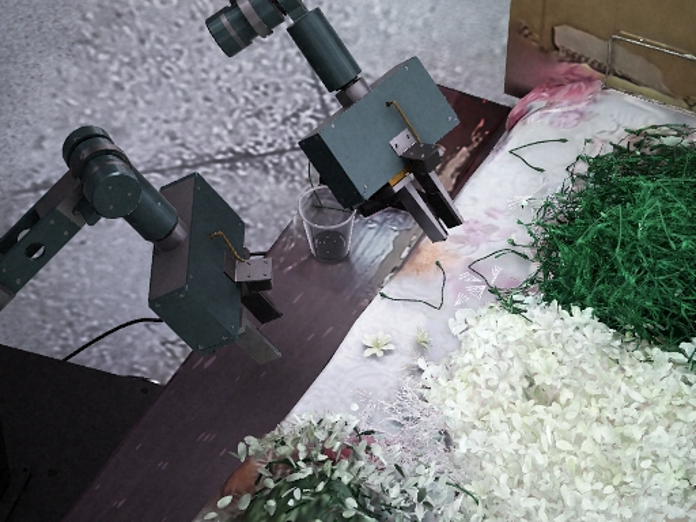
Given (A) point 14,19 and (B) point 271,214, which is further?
(A) point 14,19

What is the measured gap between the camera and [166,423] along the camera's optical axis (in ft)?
8.939

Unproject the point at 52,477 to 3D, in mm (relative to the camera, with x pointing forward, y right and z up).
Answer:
(3006, -378, -277)

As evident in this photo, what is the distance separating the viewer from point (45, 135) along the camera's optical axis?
12.504 feet

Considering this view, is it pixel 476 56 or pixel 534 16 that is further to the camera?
pixel 476 56

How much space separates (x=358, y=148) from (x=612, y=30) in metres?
0.437

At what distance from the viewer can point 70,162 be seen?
207.4cm

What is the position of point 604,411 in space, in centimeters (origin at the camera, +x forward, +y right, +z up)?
(229.2, 25.0, -14.6)

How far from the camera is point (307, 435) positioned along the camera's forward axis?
7.366 ft

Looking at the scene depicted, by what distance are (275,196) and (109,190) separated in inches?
66.66

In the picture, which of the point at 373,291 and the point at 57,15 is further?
the point at 57,15

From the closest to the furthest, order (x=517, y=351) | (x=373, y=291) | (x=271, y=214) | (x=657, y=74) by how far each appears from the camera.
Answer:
(x=517, y=351) < (x=657, y=74) < (x=373, y=291) < (x=271, y=214)

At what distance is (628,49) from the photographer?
8.689ft

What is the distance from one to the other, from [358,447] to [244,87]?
1.742 metres

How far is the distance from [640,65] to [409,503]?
0.667 m

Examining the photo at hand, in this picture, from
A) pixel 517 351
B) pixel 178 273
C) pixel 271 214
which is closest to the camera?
pixel 178 273

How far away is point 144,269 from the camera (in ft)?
11.844

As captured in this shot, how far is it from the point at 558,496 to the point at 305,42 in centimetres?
51.8

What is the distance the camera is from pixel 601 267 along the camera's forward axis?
2.368m

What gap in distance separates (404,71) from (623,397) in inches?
15.88

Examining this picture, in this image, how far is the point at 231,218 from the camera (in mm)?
2247

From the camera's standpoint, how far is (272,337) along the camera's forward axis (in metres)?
2.813

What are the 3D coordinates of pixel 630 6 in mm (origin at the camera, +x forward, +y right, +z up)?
(2603, 312, 282)
